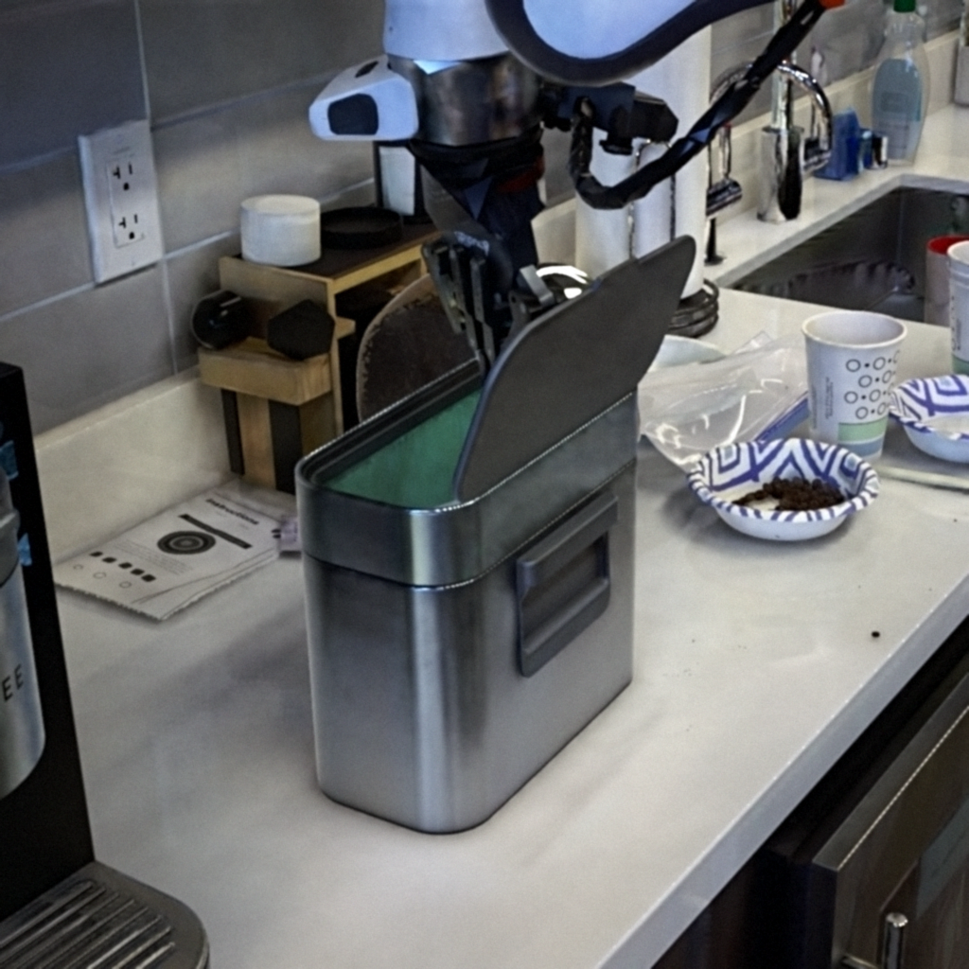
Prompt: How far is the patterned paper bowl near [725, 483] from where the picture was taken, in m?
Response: 1.46

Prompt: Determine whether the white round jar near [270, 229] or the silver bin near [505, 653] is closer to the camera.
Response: silver bin

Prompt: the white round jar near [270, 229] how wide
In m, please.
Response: 0.06

